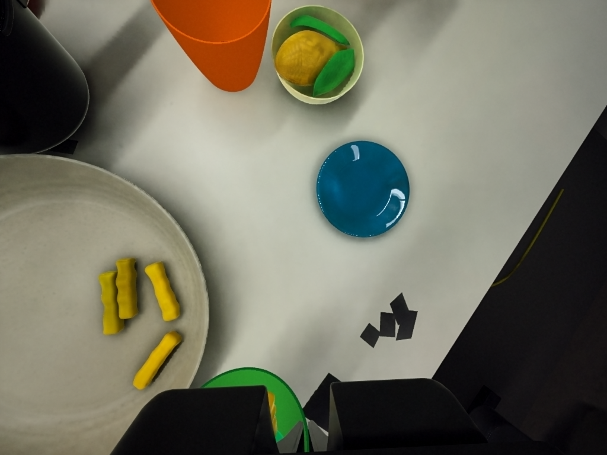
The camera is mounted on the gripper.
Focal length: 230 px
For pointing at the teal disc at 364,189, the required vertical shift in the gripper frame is up.
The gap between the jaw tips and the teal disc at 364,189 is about 20.2 cm.
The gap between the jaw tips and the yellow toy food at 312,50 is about 25.2 cm.
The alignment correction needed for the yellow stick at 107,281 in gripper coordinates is 16.6 cm left and 4.7 cm up.
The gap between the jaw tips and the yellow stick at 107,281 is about 19.3 cm.
